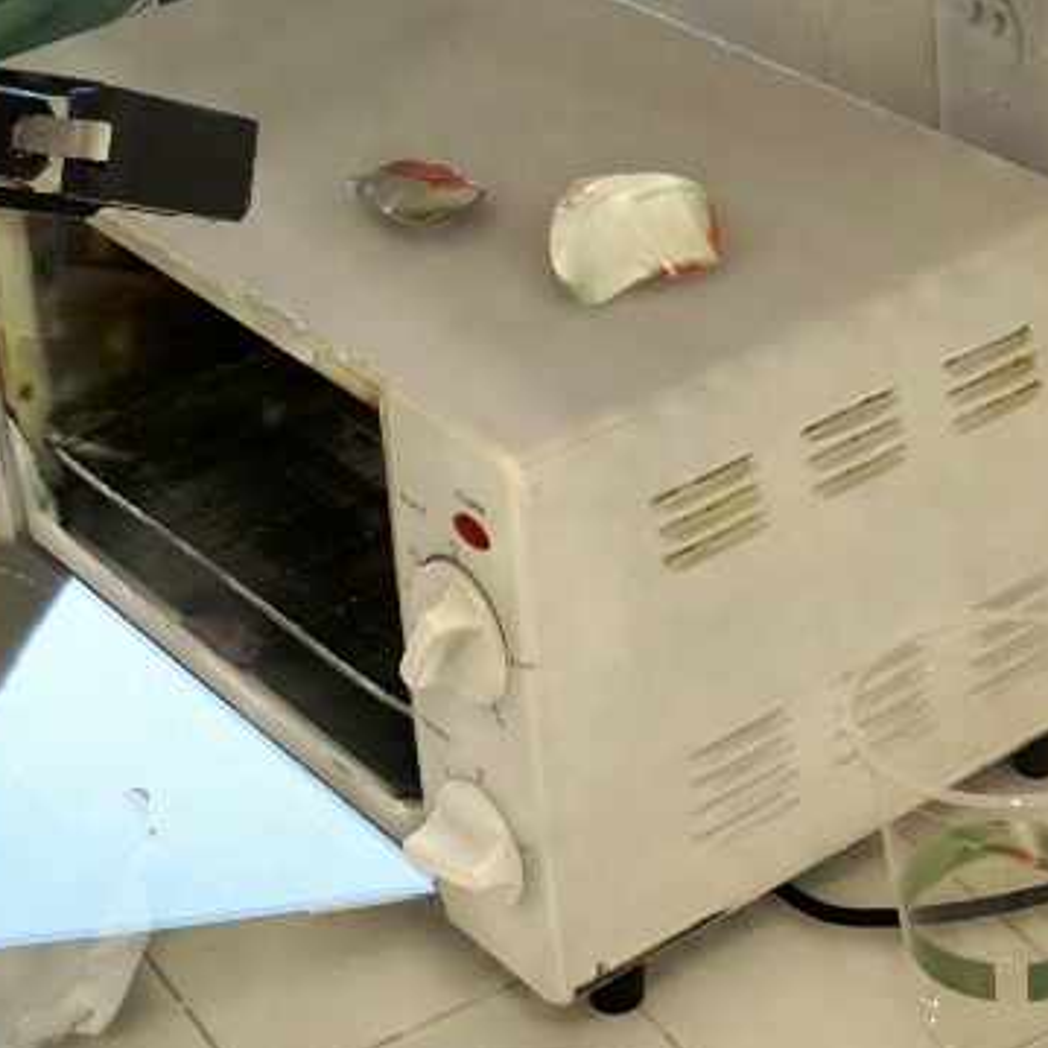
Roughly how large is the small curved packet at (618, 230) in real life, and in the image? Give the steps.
True span ≈ 5.2 cm
Endpoints: (548, 253), (711, 201)
Apparent span = √((711 − 548)² + (253 − 201)²) = 171 px
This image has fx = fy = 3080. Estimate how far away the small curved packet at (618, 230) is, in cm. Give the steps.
Depth = focal length × true span ÷ apparent span = 3080 × 5.2 ÷ 171 = 93.7 cm
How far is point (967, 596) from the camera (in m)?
0.935
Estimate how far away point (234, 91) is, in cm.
104.3
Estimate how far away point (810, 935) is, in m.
0.937
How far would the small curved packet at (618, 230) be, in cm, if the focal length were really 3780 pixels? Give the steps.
Depth = focal length × true span ÷ apparent span = 3780 × 5.2 ÷ 171 = 114.9 cm
